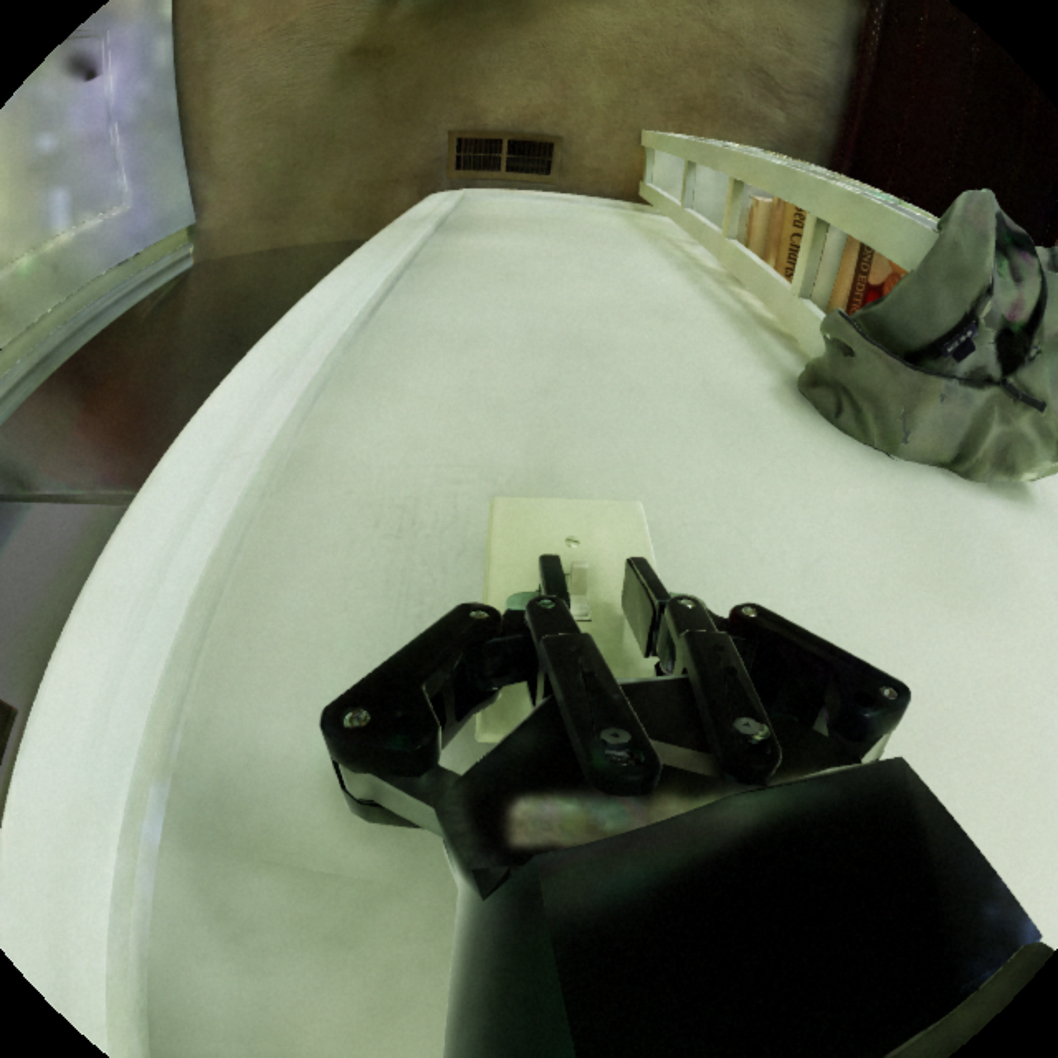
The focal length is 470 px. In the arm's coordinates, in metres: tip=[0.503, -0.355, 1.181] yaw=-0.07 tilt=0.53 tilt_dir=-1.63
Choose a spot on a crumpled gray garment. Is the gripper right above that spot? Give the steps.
Crumpled gray garment: at (957, 336)
Spot straight below the gripper: (529, 187)
Gap right in the picture ≈ 0.279 m
Gap up in the picture ≈ 0.096 m (measured parallel to the ground, though from here the point appears below the landing spot)
Picture right, in the arm's axes = (cos(yaw), sin(yaw)) = (cos(-0.07), sin(-0.07)) = (0.998, -0.070)
Picture up, in the arm's axes = (-sin(yaw), cos(yaw)) = (0.070, 0.998)
Move = gap right * picture right + gap up * picture up = 0.279 * (0.998, -0.070) + 0.096 * (0.070, 0.998) = (0.285, 0.076) m
New position = tip + move = (0.503, -0.355) + (0.285, 0.076) = (0.788, -0.279) m
Distance to move = sqrt(0.285^2 + 0.076^2) = 0.295 m
Lined up (within 0.02 m)? 0.295 >= 0.02, so no
